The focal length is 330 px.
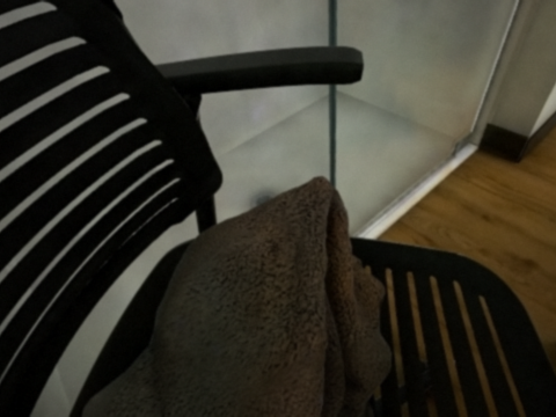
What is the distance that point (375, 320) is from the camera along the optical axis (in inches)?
11.53

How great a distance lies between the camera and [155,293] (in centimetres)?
43.7

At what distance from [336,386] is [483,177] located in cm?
117.8

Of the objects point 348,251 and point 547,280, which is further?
point 547,280

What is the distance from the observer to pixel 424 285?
0.398 metres

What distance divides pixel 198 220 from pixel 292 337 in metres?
0.315

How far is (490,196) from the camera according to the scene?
1107mm

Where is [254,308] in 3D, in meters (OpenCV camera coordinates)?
(-0.017, 0.074, 0.245)

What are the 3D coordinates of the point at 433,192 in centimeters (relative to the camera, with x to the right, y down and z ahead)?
(54.6, -5.4, 114.9)

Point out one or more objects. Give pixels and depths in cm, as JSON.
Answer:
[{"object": "black chair", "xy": [162, 103], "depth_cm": 31.5}]

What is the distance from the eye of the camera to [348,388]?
271 mm

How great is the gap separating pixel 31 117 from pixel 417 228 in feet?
3.375

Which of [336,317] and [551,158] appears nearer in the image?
[336,317]

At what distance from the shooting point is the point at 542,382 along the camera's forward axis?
31.3cm

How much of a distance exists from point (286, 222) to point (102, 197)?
6.65 inches

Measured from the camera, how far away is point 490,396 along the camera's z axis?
2.356 ft

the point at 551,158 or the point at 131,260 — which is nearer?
the point at 131,260

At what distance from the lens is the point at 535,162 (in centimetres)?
118.9
